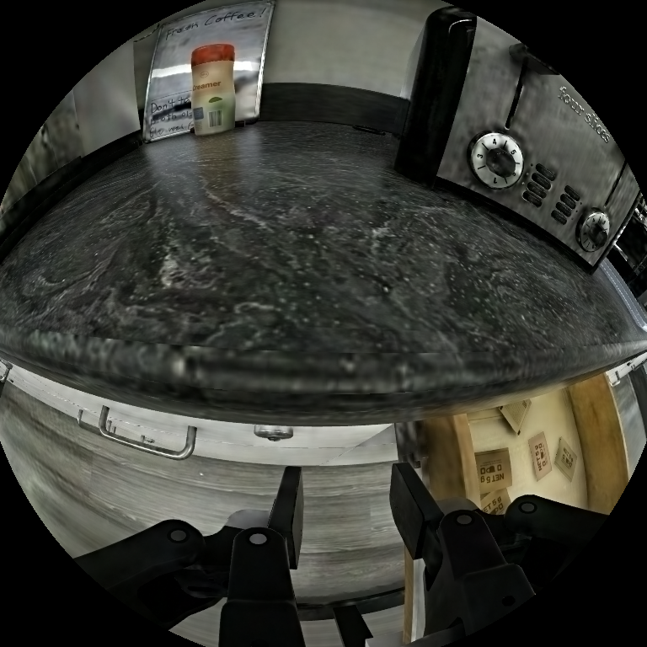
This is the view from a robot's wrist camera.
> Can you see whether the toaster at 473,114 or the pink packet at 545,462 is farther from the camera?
The pink packet
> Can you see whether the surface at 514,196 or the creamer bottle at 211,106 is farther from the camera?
The creamer bottle at 211,106
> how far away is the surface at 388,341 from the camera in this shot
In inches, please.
Approx. 2.6 inches
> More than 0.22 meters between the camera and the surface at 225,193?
No
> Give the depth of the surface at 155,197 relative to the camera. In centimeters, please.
Approx. 11.8 centimeters
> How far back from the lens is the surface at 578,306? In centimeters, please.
Approx. 10.0 centimeters
